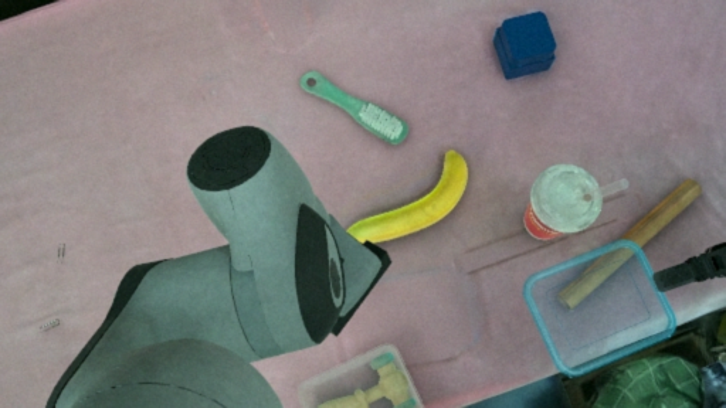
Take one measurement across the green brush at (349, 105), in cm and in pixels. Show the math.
Physical size ≈ 17.2 cm
Edges: (300, 78), (405, 136)
Size in the image = √((405 - 300)² + (136 - 78)²) = 120 px
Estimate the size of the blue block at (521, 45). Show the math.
Physical size ≈ 8.5 cm
Edges: (496, 52), (554, 38)
Size in the image = √((554 - 496)² + (52 - 38)²) = 60 px
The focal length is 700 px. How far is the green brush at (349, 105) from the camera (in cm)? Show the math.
Depth = focal length · physical size / size in the image = 700 · 17.2 / 120 = 100.3 cm
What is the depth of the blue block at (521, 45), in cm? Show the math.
Depth = focal length · physical size / size in the image = 700 · 8.5 / 60 = 99.2 cm
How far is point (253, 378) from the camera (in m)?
0.329
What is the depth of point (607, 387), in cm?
125.1
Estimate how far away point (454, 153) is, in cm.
94.8
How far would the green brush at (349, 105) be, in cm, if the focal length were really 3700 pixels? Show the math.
Depth = focal length · physical size / size in the image = 3700 · 17.2 / 120 = 530.3 cm
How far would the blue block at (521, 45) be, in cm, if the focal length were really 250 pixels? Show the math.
Depth = focal length · physical size / size in the image = 250 · 8.5 / 60 = 35.4 cm
